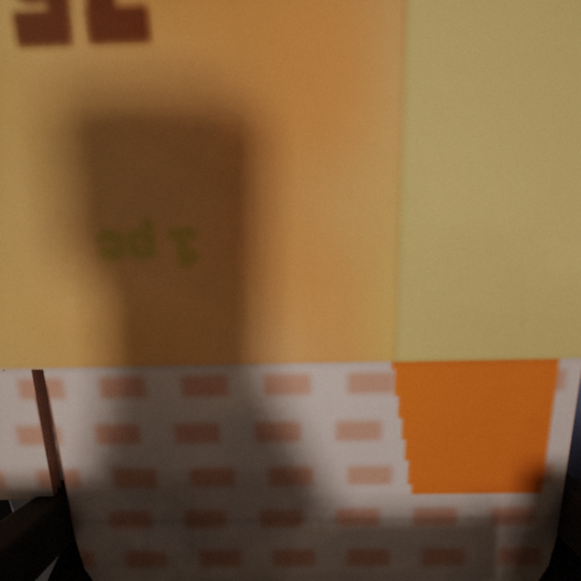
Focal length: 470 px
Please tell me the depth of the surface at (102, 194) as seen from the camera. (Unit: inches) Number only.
2.8
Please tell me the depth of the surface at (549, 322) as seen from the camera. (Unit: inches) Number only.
2.9
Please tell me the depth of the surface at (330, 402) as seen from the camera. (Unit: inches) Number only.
3.1
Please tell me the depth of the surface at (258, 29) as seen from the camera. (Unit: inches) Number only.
2.5
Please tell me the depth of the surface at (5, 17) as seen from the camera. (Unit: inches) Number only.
2.6
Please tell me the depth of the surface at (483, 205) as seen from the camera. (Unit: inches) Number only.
2.8
